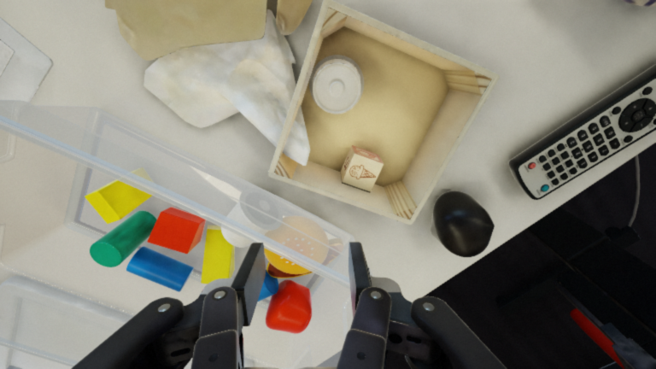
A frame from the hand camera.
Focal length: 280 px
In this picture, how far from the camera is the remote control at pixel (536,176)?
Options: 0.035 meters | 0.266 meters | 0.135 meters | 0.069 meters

0.266 meters

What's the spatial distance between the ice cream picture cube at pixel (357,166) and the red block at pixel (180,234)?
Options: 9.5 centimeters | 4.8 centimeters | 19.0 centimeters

19.0 centimeters

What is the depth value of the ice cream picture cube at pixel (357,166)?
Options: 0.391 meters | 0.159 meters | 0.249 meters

0.249 meters

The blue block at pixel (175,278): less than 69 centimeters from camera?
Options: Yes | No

Yes

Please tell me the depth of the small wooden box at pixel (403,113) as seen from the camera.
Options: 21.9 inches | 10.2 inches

10.2 inches

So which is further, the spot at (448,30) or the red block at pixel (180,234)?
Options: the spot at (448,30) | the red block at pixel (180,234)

the red block at pixel (180,234)

